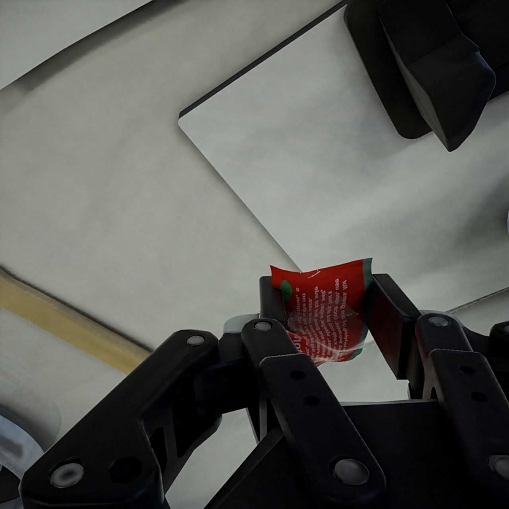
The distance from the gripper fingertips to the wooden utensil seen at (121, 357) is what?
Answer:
0.190 m
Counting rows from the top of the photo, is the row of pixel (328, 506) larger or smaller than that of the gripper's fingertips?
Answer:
larger
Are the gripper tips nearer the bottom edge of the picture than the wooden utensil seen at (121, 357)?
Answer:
no
